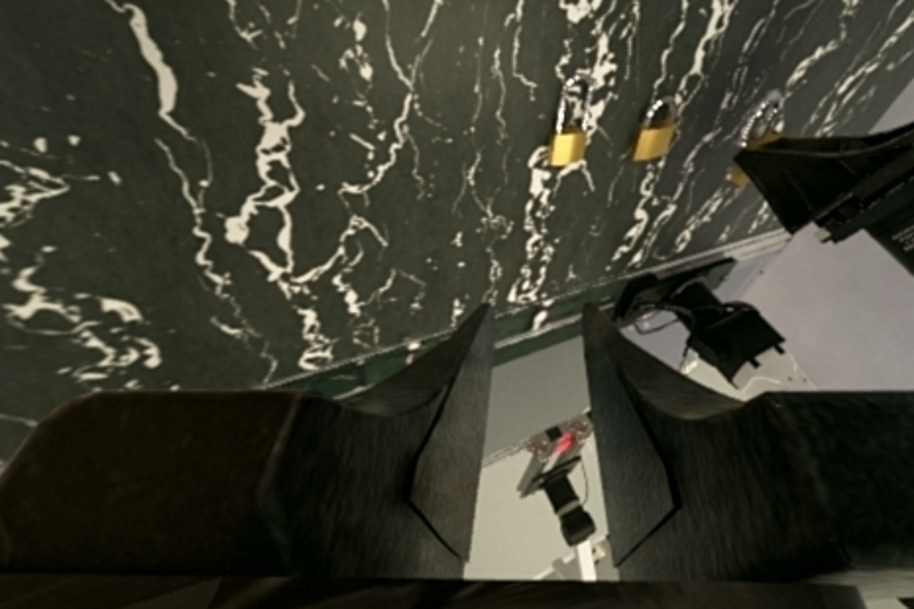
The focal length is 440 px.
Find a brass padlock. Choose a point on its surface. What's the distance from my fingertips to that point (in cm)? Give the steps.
Where the fingertips would meet: at (535, 297), depth ≈ 14.1 cm
Brass padlock: at (645, 146), depth ≈ 38.4 cm
Ahead = object depth − fingertip depth = 38.4 − 14.1 = 24.3 cm
Right of the fingertips ≈ 10.2 cm
Down from the fingertips ≈ -10.5 cm
Total distance = √(ahead² + right² + down²) = √(24.3² + 10.2² + (-10.5)²) = 28.4 cm
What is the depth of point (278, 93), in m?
0.232
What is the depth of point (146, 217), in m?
0.246
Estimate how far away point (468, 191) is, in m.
0.344
